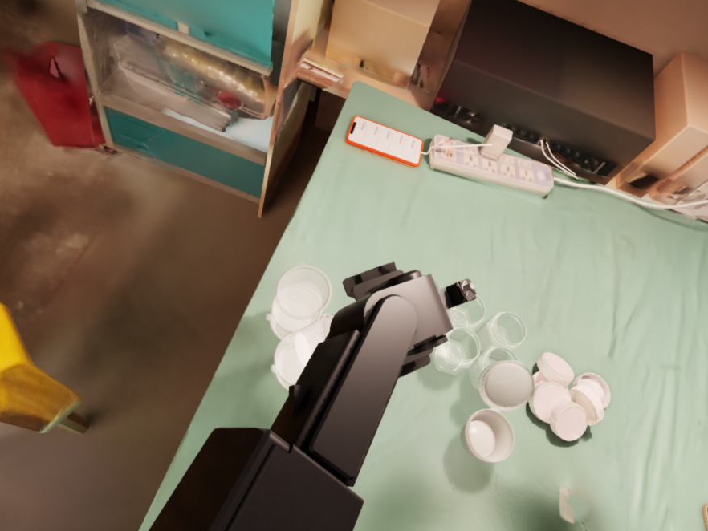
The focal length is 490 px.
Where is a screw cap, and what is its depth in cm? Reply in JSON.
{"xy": [540, 407], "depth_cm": 75.2}
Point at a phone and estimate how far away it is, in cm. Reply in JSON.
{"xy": [387, 144], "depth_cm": 96.2}
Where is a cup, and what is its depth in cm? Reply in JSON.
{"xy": [311, 292], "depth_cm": 64.7}
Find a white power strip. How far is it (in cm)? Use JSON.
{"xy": [502, 172], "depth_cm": 96.2}
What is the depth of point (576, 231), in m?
0.97
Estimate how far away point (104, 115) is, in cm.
127.8
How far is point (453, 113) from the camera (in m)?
1.07
